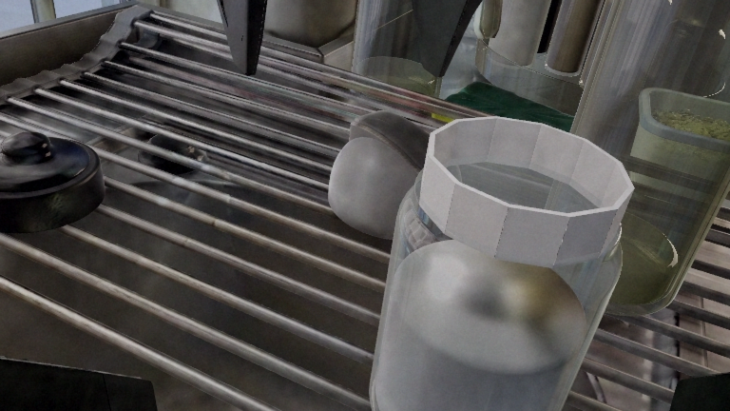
1. Depth of the white lidded jar near (462, 284) from the viewer, in cm?
About 14.6 centimeters.
2. Is the spot at (278, 111) in front of the spot at (277, 321), as seen from the camera?
No.
3. the spot at (246, 5) further than 40 centimeters from cam
No.
4. What's the spatial distance between the spot at (246, 5) and the white lidded jar near (462, 284), in cm?
approx 11.2 centimeters
5. Calculate the distance from the spot at (35, 142) to the spot at (365, 225). Give it in cm.
I'd say 15.7 centimeters.
6. Which of the spot at (366, 284) or the spot at (607, 225) is the shorter distance from the camera?
The spot at (607, 225) is closest.
7. Estimate the camera's range to the spot at (365, 225). Give it in cm.
I'd say 29.1 centimeters.
